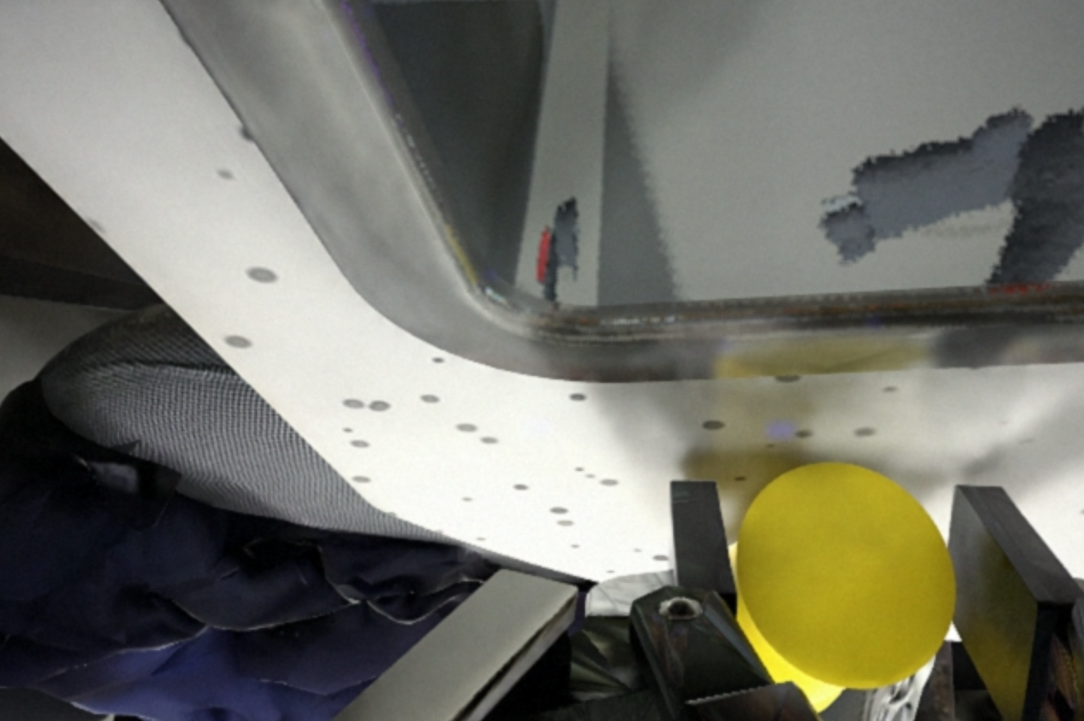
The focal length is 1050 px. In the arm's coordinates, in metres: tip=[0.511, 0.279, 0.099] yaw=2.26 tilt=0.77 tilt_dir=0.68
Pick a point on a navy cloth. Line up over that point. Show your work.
Navy cloth: at (332, 573)
Where the gripper would land: (826, 506)
Error right in the picture ≈ -0.181 m
Error up in the picture ≈ -0.339 m
Picture right, in the arm's axes = (cos(yaw), sin(yaw)) = (cos(2.26), sin(2.26)) = (-0.636, 0.772)
Picture up, in the arm's axes = (-sin(yaw), cos(yaw)) = (-0.772, -0.636)
Move = error right * picture right + error up * picture up = -0.181 * (-0.636, 0.772) + (-0.339) * (-0.772, -0.636) = (0.377, 0.076) m
Target = tip + move = (0.511, 0.279) + (0.377, 0.076) = (0.888, 0.355) m
Distance to move = sqrt(0.377^2 + 0.076^2) = 0.385 m
Already lined up (within 0.02 m)? 0.385 >= 0.02, so no
